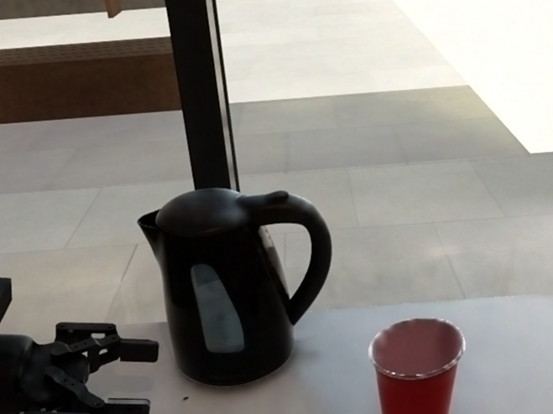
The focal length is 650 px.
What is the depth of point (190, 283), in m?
0.73
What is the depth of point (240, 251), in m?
0.73
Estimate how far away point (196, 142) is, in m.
0.87
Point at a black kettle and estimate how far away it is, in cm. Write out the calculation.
Pixel: (201, 277)
Opposite edges: (223, 188), (272, 372)
Size in the image = sqrt((272 - 223)^2 + (372 - 188)^2) = 190 px
Actual size: about 22.9 cm
Distance from the camera = focal length * actual size / size in the image = 650 * 22.9 / 190 = 78.3 cm
